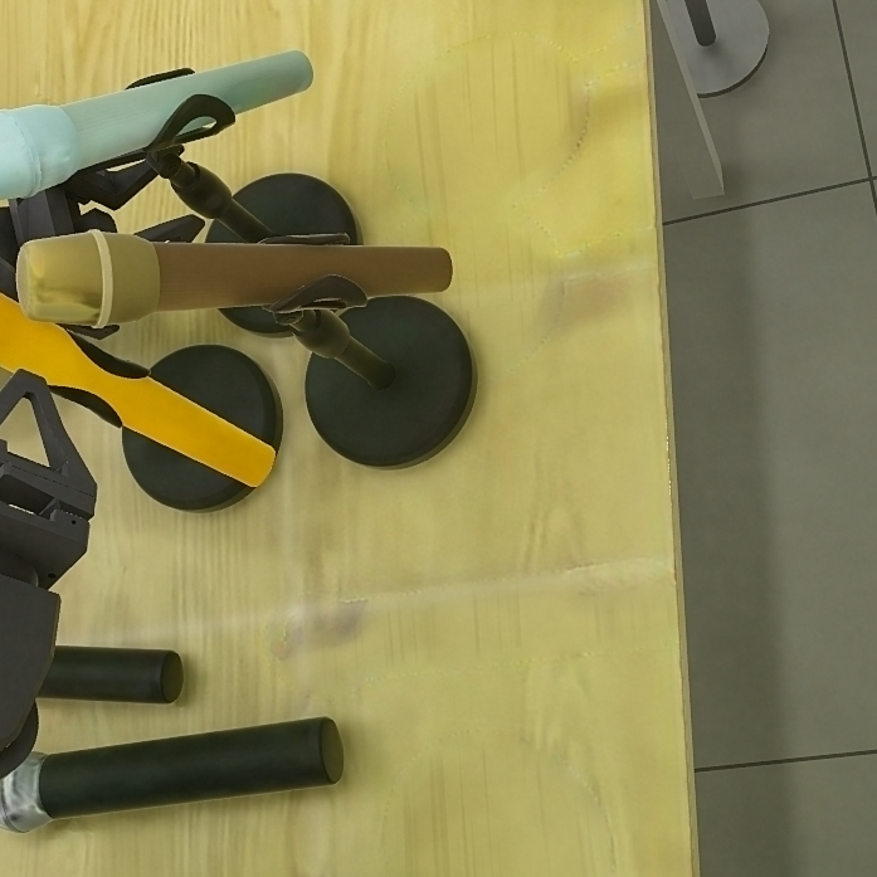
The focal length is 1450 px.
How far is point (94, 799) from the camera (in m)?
0.866
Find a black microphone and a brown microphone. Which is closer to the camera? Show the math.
Black microphone: pixel (273, 764), depth ≈ 83.4 cm
Brown microphone: pixel (121, 282), depth ≈ 66.3 cm
Comparison: 66.3 < 83.4
Closer: brown microphone
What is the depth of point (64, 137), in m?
0.716
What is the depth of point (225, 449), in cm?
78.1
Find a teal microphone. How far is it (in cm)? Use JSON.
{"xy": [66, 136], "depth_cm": 71.7}
